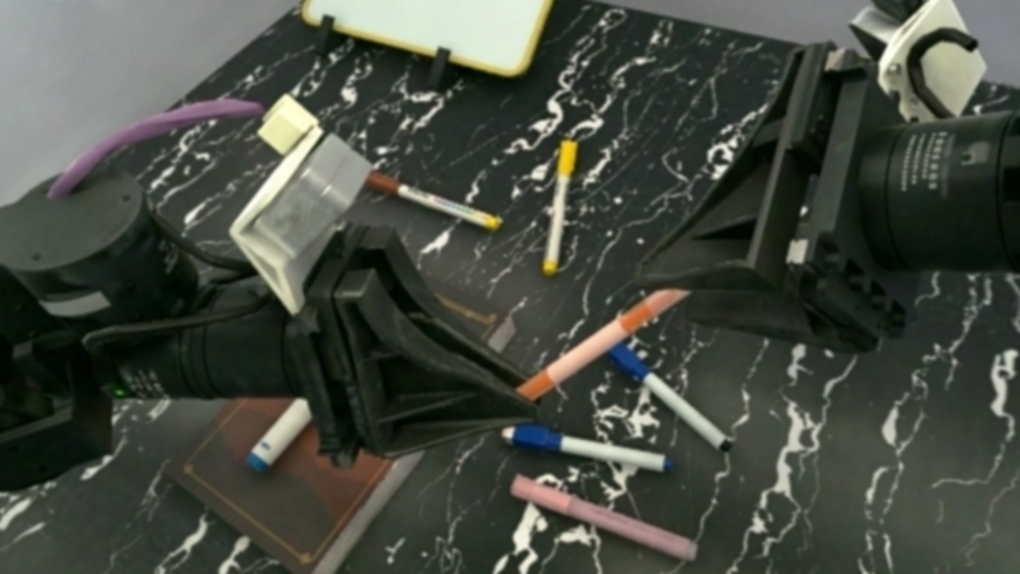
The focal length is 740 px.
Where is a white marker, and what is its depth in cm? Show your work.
Pixel: (617, 452)
Opposite edges: (562, 443), (672, 465)
Apparent size = √((672 - 562)² + (465 - 443)²) = 112 px
Actual size ≈ 7.3 cm
Distance = focal length × actual size / apparent size = 740 × 7.3 / 112 = 48.2 cm
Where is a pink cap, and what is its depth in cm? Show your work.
Pixel: (561, 503)
Opposite edges: (512, 483), (568, 504)
Apparent size = √((568 - 512)² + (504 - 483)²) = 60 px
Actual size ≈ 3.8 cm
Distance = focal length × actual size / apparent size = 740 × 3.8 / 60 = 46.9 cm
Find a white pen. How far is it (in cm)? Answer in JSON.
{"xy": [556, 229], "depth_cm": 60.2}
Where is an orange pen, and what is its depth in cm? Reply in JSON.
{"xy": [615, 328], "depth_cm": 35.7}
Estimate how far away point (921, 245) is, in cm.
26.1
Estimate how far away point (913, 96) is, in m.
0.30
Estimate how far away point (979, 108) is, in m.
0.66
